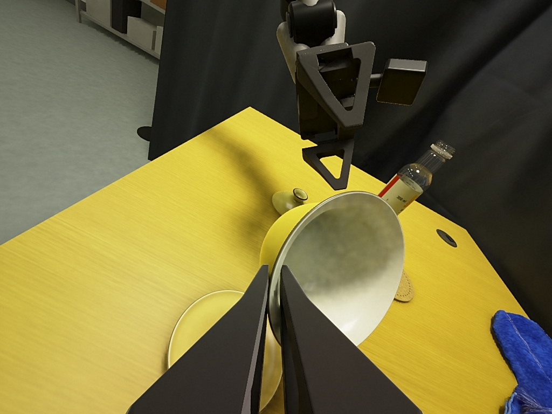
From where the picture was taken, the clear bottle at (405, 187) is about 43.3 centimeters away.
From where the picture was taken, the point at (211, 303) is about 20.5 centimeters away.
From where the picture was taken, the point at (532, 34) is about 67.6 centimeters away.
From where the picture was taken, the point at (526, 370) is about 33.4 centimeters away.
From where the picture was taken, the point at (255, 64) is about 99.0 centimeters away.
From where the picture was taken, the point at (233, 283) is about 24.8 centimeters away.
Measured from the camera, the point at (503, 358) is 35.6 centimeters away.
